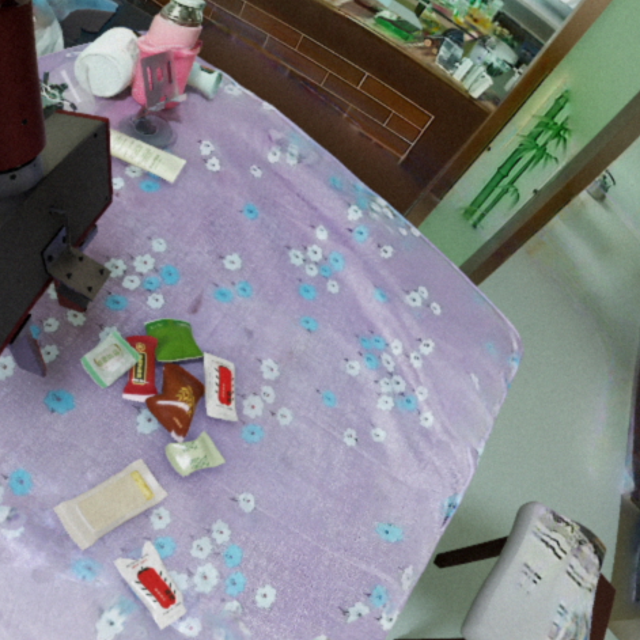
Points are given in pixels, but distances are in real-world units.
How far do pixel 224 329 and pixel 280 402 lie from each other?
10.2 centimetres

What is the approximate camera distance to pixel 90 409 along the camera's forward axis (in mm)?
423

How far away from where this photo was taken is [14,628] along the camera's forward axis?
284 mm

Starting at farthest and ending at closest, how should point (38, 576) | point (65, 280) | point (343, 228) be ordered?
point (343, 228), point (38, 576), point (65, 280)

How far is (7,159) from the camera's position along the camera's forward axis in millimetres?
205

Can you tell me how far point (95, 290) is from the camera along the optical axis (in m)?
0.289

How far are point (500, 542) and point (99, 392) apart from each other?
111.3cm

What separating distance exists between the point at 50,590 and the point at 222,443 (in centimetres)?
21.6

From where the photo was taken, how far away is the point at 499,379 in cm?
71.1

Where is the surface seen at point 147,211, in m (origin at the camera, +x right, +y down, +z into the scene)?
(-0.208, -0.138, 0.578)

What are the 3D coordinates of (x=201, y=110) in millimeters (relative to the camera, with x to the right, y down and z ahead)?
(-179, -343, 744)

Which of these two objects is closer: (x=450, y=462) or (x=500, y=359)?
(x=450, y=462)

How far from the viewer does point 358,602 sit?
44.1cm

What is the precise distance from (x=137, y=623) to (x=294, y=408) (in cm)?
27.5

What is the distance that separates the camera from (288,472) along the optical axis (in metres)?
0.486

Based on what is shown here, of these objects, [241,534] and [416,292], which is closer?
[241,534]

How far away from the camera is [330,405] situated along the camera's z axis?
1.824 ft
